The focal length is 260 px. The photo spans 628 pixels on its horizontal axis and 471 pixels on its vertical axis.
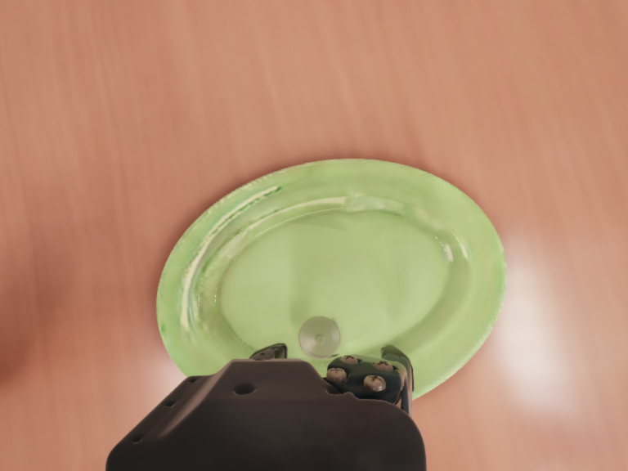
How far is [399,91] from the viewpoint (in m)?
0.194

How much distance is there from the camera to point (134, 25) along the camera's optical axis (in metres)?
0.189

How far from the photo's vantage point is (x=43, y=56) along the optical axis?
0.602ft

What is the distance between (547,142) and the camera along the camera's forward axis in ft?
0.643

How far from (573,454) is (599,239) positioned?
0.496 ft

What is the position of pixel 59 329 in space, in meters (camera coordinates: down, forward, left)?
(0.061, 0.166, 0.165)

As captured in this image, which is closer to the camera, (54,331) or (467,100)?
(54,331)

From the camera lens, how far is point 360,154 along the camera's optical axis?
0.188 m

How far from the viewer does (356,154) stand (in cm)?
18.8

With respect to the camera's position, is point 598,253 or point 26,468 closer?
point 26,468

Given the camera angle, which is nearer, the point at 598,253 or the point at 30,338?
the point at 30,338

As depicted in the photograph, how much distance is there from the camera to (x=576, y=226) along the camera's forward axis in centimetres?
19.1

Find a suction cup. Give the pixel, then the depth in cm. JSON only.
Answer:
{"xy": [323, 330], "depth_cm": 16.7}

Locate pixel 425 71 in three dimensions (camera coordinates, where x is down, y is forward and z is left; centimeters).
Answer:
(-12.6, 19.7, -8.6)

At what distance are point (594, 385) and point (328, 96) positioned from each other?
11.00 inches

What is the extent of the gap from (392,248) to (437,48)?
16.1 cm

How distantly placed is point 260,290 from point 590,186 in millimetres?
258

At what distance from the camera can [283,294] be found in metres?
0.171
